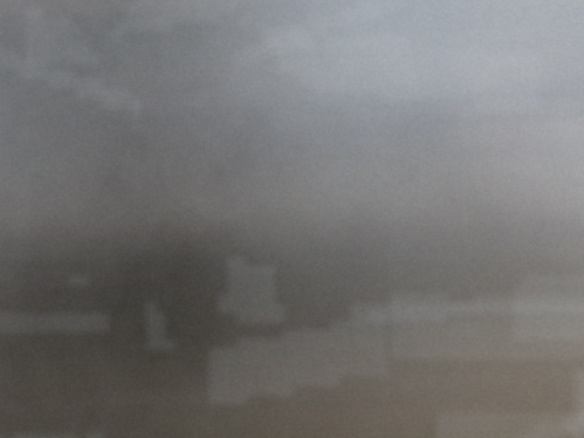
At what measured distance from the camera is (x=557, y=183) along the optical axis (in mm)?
313

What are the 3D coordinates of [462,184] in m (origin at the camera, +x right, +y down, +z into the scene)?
(0.042, -0.008, 0.315)

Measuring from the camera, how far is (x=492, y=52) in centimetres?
32.8

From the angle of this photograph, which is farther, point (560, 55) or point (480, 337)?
point (560, 55)

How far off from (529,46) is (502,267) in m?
0.060

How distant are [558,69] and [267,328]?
0.099 meters

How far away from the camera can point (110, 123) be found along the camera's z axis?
0.328 m

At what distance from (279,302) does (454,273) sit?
1.66 inches

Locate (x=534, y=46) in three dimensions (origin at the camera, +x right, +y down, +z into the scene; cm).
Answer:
(6.2, -4.4, 32.8)

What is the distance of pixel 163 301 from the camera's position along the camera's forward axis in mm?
310

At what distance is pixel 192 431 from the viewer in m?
0.298

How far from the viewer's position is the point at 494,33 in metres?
0.330

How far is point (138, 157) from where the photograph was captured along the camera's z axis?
324 millimetres

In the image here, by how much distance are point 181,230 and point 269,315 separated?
3.1 centimetres

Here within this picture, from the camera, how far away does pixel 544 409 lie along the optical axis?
29.4 cm

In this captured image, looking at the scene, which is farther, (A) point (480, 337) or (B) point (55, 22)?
(B) point (55, 22)

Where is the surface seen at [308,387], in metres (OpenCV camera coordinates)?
(0.004, 0.038, 0.300)

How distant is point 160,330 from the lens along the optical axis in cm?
30.7

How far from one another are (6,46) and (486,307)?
0.462ft
